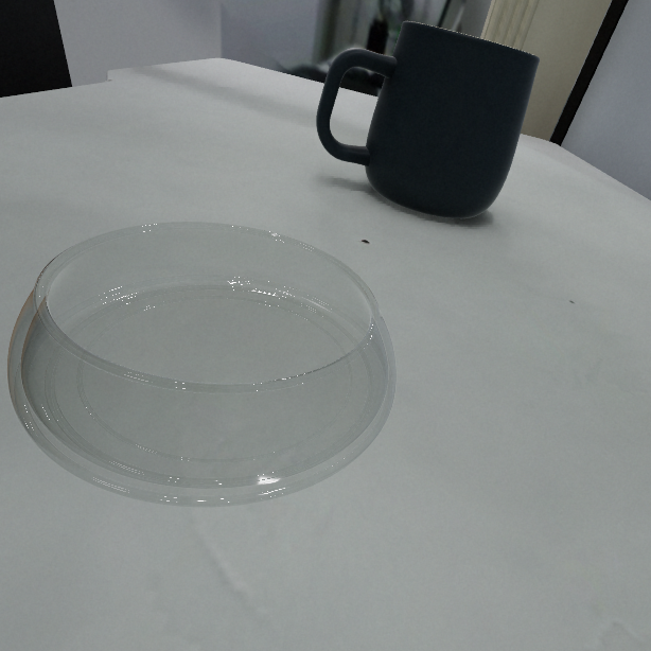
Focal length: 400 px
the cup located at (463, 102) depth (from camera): 0.23 metres
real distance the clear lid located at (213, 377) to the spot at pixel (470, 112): 0.21 metres
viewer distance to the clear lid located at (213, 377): 0.11 metres
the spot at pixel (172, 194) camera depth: 0.22 metres
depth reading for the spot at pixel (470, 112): 0.24 metres
